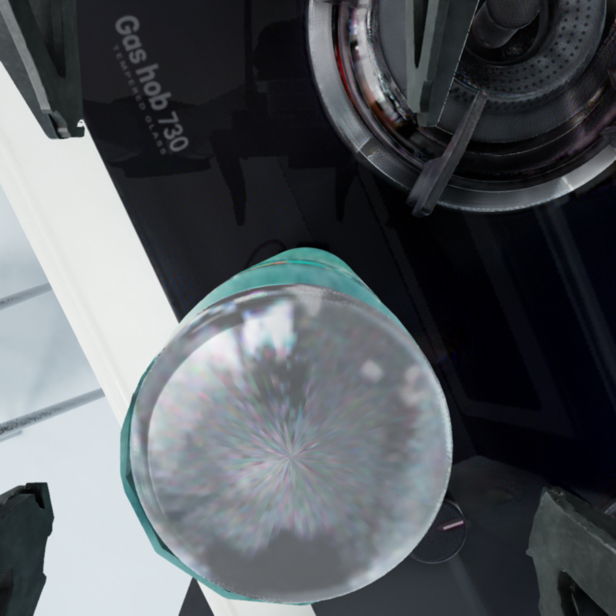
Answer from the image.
What's the depth of pixel (x=202, y=25) in this frame, in inches? Round it. Answer in JSON. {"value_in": 12}
Checking: how far is the gas hob at (x=429, y=183) from my camera right now, in inches? Round it. Answer in JSON. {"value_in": 10}
Find the depth of pixel (x=492, y=37). I need it in inches. Round it. Answer in JSON. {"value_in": 11}
How far is pixel (x=391, y=389) away from the gas hob at (x=429, y=183), in inches? Round it. Answer in JSON. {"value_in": 8}
Depth of pixel (x=18, y=287) from the viewer, in inches? Round it. Answer in JSON. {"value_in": 44}
How long would a straight line from pixel (x=492, y=37) to pixel (x=202, y=25) be, in inches? Round it. Answer in JSON. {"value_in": 7}
Along the viewing direction, how far away is pixel (x=223, y=527), in inches? Round it. Answer in JSON. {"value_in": 3}
